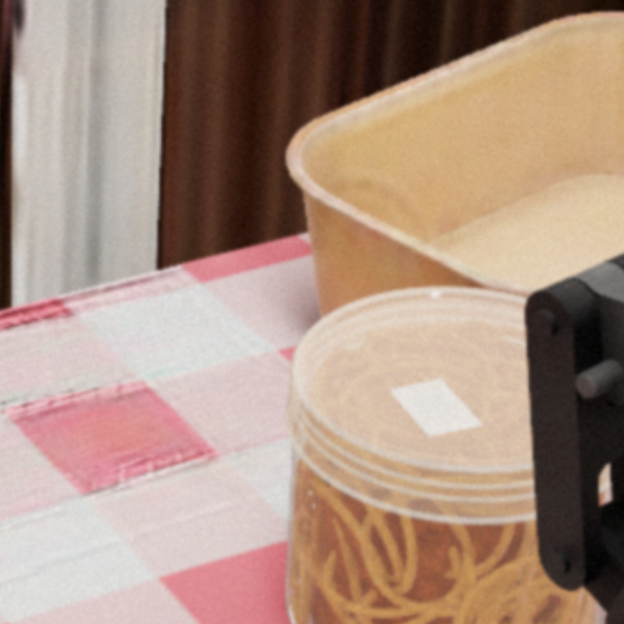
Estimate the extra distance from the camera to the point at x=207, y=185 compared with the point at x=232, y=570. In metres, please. 0.428 meters
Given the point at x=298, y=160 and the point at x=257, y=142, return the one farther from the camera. the point at x=257, y=142
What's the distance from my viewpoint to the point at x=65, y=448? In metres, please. 0.756 meters
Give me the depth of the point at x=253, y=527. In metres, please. 0.729 meters
